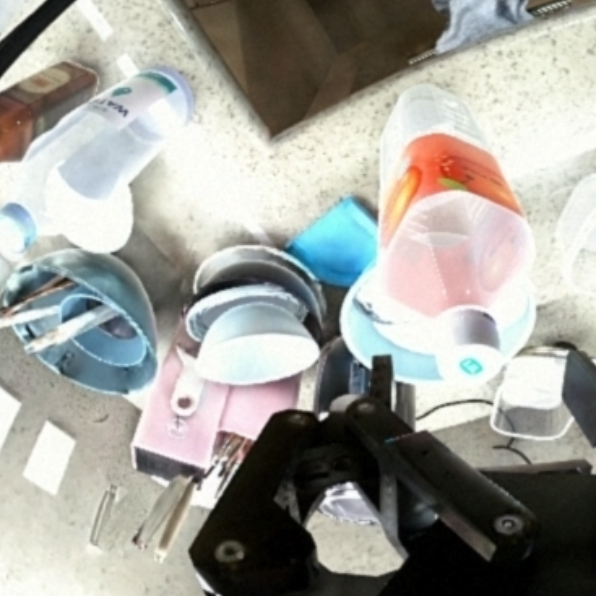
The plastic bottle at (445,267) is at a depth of 0.196 meters.
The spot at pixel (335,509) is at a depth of 0.498 meters.
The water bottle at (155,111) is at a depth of 0.351 meters.
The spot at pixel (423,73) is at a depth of 0.365 meters.
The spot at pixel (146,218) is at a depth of 0.540 meters.
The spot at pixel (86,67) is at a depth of 0.407 meters.
